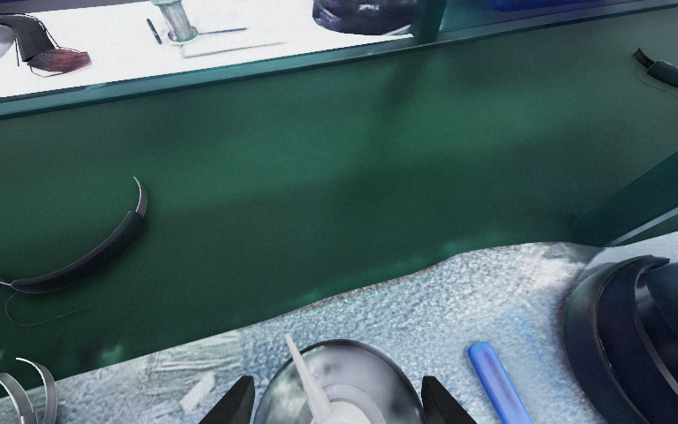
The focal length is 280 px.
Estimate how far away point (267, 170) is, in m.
0.397
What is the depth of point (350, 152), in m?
0.414
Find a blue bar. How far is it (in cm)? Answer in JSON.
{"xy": [494, 390], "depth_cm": 24.1}
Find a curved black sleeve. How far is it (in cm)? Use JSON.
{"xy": [111, 247], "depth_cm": 31.6}
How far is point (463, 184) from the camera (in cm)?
38.4
